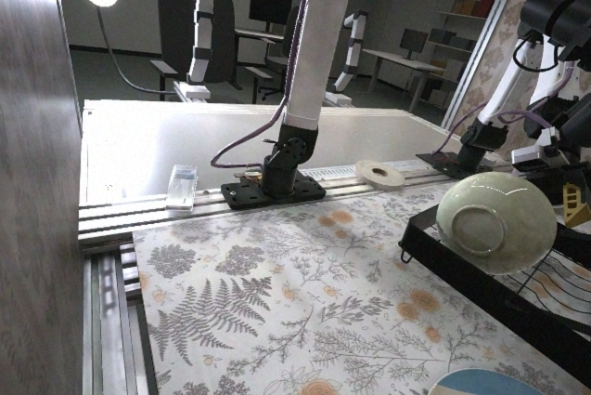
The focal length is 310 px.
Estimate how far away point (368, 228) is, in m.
0.569
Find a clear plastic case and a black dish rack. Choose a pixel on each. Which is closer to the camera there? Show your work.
Clear plastic case: pixel (186, 185), depth ≈ 53.7 cm
Black dish rack: pixel (436, 258), depth ≈ 45.2 cm
Comparison: 45.2 < 53.7
Closer: black dish rack
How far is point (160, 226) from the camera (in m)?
0.471
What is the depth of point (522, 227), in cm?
40.7
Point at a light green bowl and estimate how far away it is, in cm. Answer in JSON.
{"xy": [511, 230], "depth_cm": 41.3}
